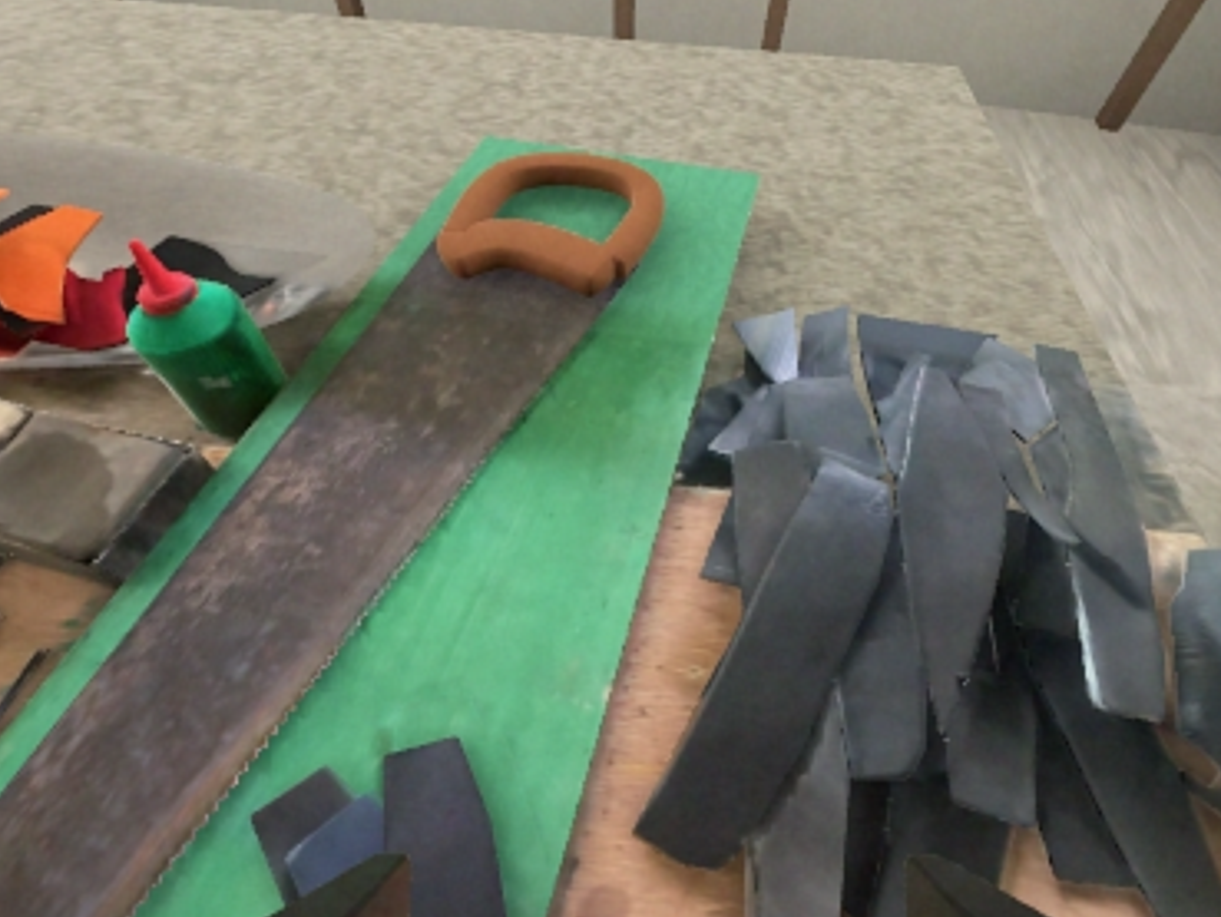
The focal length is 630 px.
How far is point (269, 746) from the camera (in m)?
0.25
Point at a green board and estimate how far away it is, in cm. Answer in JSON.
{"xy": [557, 597], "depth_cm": 29.1}
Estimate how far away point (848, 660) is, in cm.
24.2
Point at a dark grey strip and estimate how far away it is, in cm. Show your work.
Location: (779, 683)
Endpoints: (680, 863), (873, 476)
Size in pixels = √((873 − 680)² + (863 − 476)²) = 432 px
Real size ≈ 16.7 cm
Depth = focal length × real size / size in pixels = 630 × 16.7 / 432 = 24.4 cm
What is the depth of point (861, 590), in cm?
24.9
